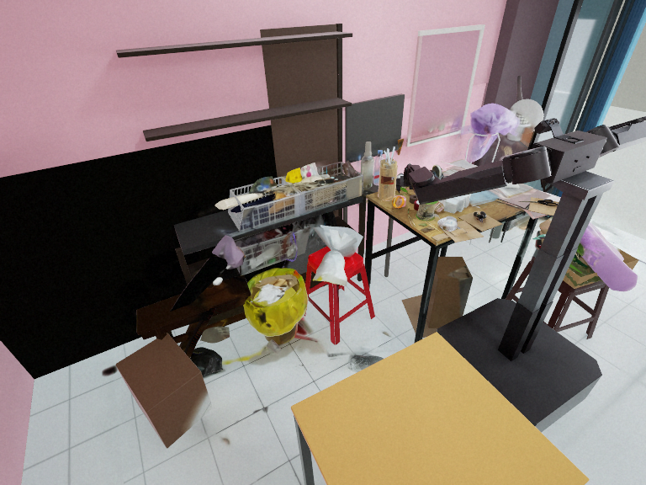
The purple wrapping seen at column 612, row 259 has a depth from the camera of 1.73 metres.
Looking at point column 467, row 179 and the small stool seen at column 604, row 290, the one further back is the small stool seen at column 604, row 290.
The z-distance from the camera to point column 262, row 279 is 2.11 metres.
The red plastic stool seen at column 353, row 266 has a depth from the camera of 2.04 metres.
From the lens, the basket seen at column 341, row 189 is about 2.14 metres away.
Relative to the camera, point column 416, row 305 sits at a depth of 2.42 metres.
